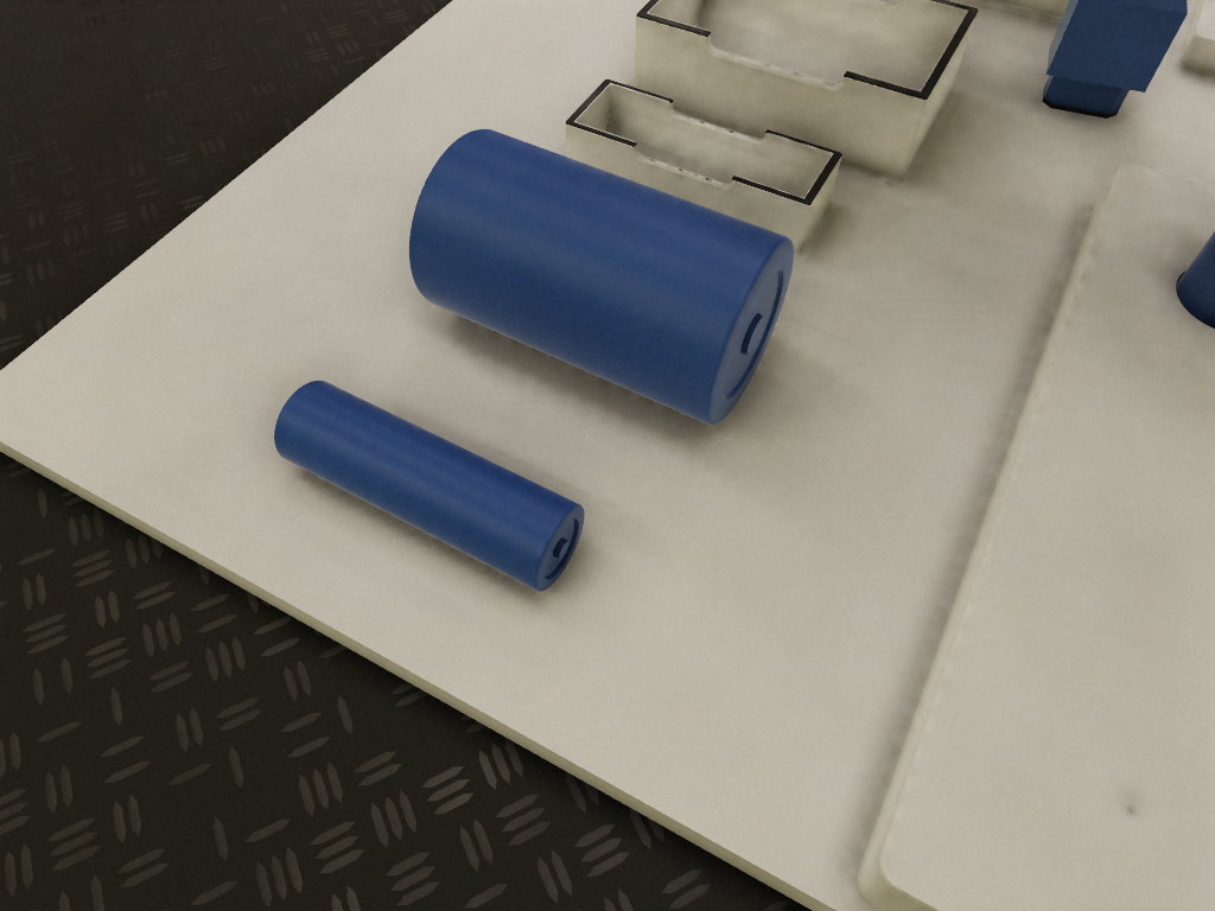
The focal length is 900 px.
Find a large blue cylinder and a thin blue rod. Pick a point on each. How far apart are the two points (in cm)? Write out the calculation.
Large blue cylinder: at (557, 242), depth ≈ 14.0 cm
Thin blue rod: at (468, 502), depth ≈ 13.1 cm
Offset across the image ≈ 4.2 cm
Depth offset = 14.0 − 13.1 = 0.9 cm
Straight-line distance = √(offset across the image² + depth offset²) = √(4.2² + 0.9²) = 4.3 cm
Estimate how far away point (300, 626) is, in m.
0.143
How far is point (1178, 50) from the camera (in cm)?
22.3
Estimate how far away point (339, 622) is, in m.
0.135
